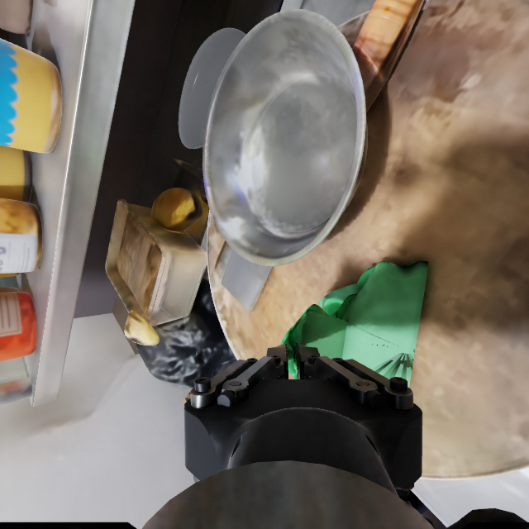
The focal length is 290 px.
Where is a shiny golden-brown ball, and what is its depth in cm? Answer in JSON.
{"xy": [172, 213], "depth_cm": 50.2}
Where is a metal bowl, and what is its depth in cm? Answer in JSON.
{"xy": [274, 148], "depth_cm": 30.8}
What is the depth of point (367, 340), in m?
0.254
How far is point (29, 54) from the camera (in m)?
0.253
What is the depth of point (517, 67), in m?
0.199
